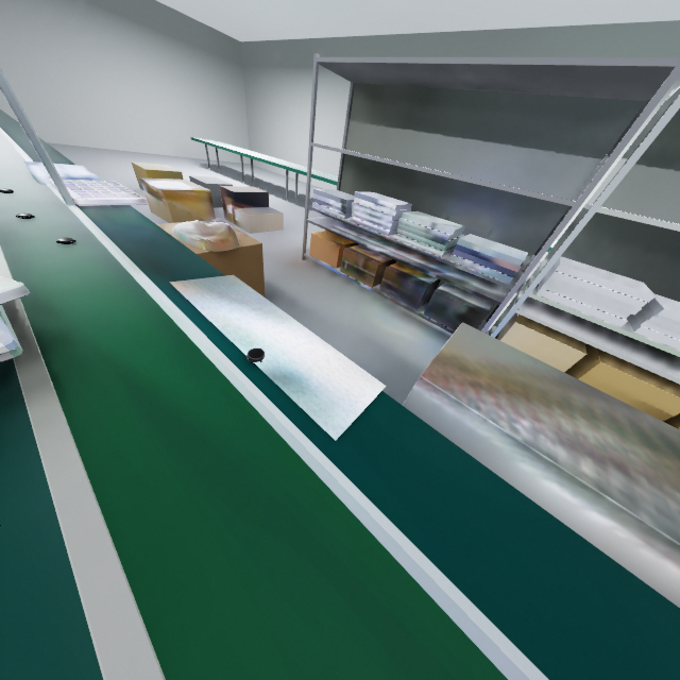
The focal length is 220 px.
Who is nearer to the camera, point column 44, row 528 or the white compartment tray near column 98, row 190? Point column 44, row 528
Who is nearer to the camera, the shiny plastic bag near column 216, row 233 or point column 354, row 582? Point column 354, row 582
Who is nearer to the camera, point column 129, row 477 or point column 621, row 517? Point column 129, row 477
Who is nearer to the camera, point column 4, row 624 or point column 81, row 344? Point column 4, row 624
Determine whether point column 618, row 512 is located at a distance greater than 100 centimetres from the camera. No
